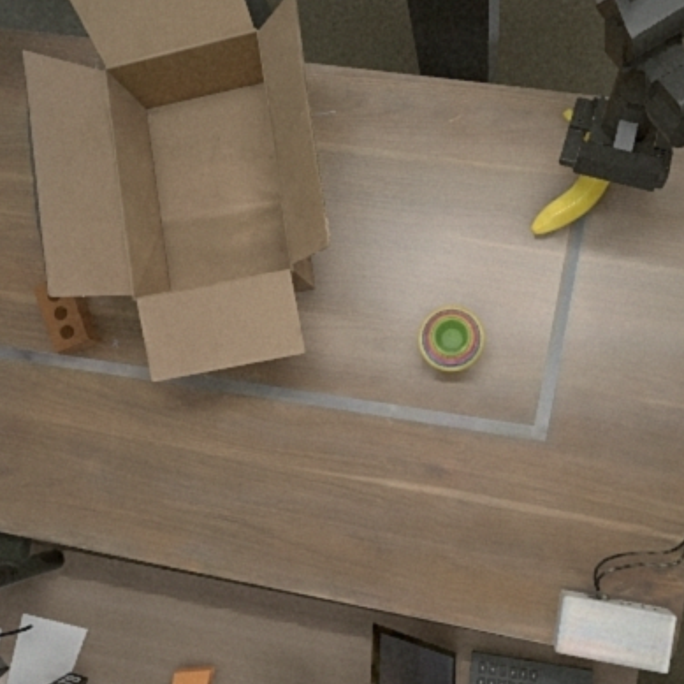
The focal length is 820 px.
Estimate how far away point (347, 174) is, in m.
1.146
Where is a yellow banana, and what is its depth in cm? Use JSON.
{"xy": [579, 199], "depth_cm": 106.6}
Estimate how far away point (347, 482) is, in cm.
112.7
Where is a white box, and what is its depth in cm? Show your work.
Location: (632, 639)
Endpoints: (555, 618), (673, 641)
Apparent size = sqrt((673 - 555)**2 + (641 - 618)**2) = 120 px
True size ~ 14.4 cm
Depth = focal length * true size / apparent size = 820 * 14.4 / 120 = 98.4 cm
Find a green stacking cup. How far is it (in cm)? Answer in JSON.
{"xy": [452, 329], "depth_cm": 106.7}
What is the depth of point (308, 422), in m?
1.138
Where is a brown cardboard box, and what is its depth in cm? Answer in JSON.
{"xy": [231, 159], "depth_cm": 116.2}
